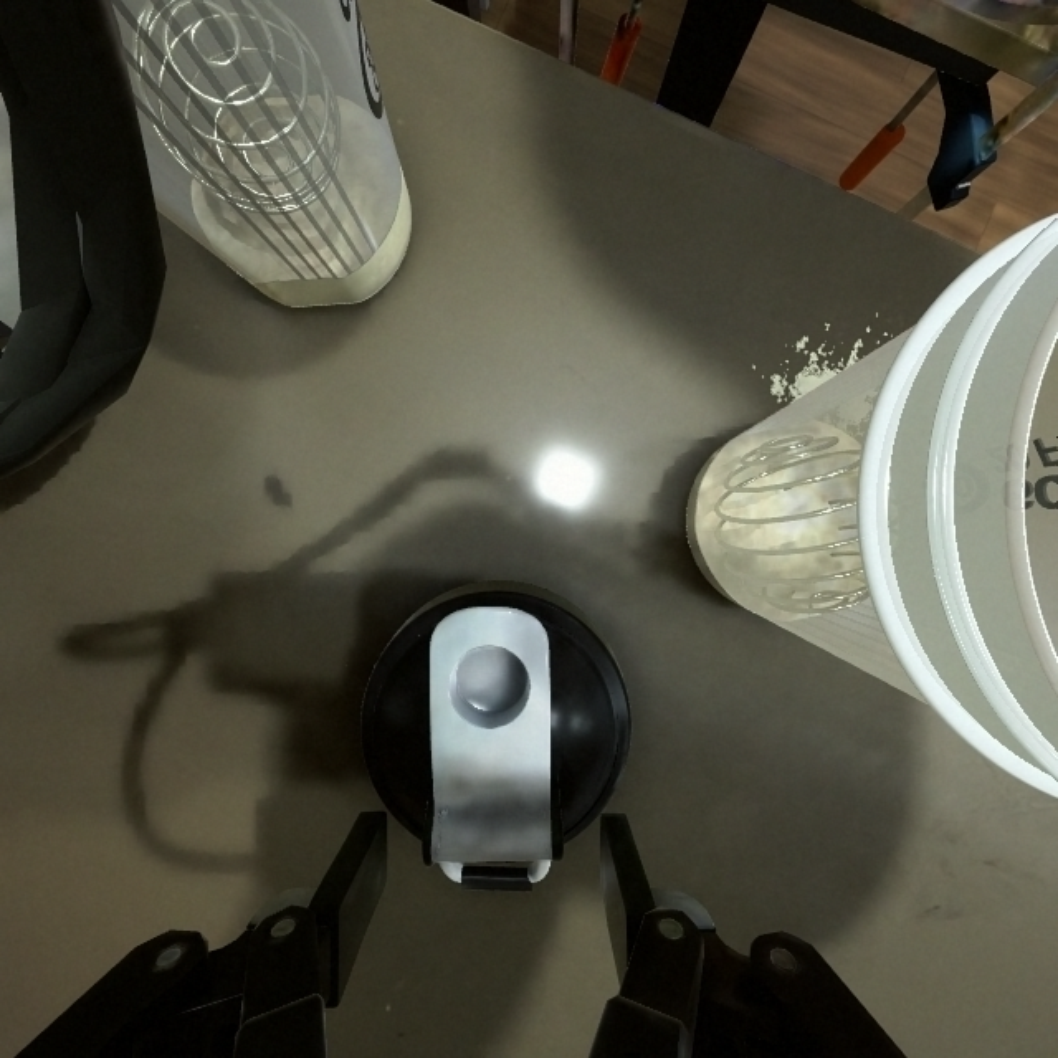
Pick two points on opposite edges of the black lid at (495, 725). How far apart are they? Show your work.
True span ≈ 9.3 cm
Endpoints: (408, 831), (587, 616)
Span in the image = √((587 - 408)² + (831 - 616)²) = 280 px
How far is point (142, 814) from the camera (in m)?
0.184
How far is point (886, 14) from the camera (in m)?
0.340
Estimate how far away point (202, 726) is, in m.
0.184
